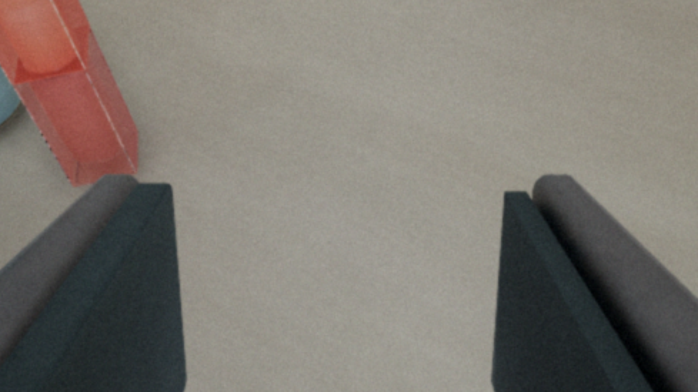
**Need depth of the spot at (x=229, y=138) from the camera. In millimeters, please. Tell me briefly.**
Close to 246 mm.

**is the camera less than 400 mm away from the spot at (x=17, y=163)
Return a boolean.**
True

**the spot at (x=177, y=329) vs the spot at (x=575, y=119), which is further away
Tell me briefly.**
It's the spot at (x=575, y=119).

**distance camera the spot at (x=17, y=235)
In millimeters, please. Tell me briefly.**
The spot at (x=17, y=235) sits about 231 mm away.

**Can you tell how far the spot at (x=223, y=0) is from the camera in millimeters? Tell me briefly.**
It's roughly 292 mm from the lens.

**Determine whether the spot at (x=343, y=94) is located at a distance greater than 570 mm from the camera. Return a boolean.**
False

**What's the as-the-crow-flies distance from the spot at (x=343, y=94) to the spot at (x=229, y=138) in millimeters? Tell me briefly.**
38 mm

